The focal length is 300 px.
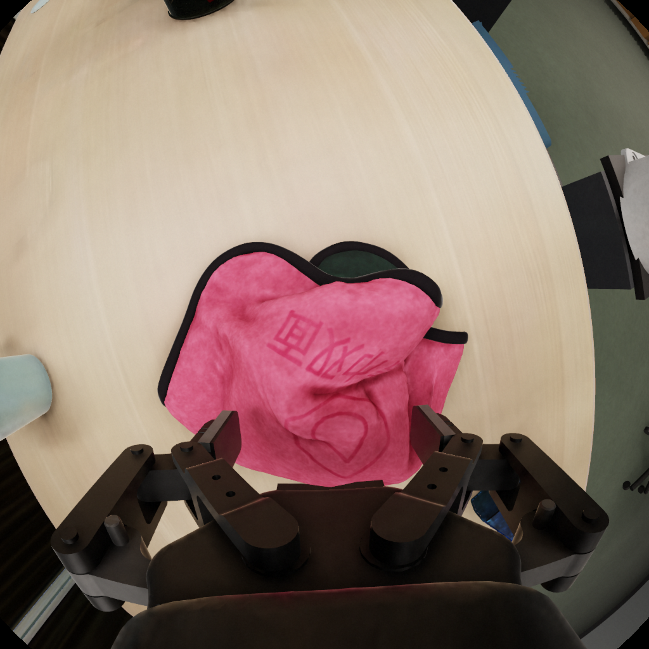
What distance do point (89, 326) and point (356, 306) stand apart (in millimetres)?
225

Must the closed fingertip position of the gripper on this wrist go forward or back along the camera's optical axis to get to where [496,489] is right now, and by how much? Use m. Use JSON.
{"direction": "back", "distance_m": 0.058}

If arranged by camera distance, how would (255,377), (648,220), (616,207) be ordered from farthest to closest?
(616,207) > (648,220) > (255,377)

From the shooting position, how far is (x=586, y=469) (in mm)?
237

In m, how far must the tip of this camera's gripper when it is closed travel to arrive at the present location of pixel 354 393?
0.022

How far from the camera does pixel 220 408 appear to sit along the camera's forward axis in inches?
7.16

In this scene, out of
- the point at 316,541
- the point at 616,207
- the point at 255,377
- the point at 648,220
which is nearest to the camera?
the point at 316,541

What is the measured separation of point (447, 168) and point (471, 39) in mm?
185

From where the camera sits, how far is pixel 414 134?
198mm

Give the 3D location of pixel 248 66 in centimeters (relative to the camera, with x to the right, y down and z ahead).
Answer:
(-6.6, -22.1, 18.7)

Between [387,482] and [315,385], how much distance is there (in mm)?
87

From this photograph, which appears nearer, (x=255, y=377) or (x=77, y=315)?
(x=255, y=377)

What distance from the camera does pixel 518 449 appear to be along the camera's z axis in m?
0.082

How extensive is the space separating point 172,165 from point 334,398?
0.688ft

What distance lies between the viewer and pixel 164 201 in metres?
0.197

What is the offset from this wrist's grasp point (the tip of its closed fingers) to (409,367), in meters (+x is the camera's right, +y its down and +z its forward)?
(0.055, -0.021, 0.046)

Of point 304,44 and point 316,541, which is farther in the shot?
point 304,44

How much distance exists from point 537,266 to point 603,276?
0.175 m

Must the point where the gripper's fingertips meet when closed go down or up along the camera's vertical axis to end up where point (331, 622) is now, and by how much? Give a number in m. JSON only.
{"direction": "up", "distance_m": 0.024}

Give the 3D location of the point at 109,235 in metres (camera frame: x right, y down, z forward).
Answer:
(-0.178, -0.073, 0.197)

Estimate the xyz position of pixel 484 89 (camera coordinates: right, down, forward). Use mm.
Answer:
(150, -220, 193)

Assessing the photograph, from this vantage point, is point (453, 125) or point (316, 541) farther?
point (453, 125)

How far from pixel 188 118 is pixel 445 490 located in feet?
0.931

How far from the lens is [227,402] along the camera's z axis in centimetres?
17.7

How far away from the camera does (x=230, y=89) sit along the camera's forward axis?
0.189m

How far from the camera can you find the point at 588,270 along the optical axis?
28.4 centimetres

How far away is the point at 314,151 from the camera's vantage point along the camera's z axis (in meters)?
0.197
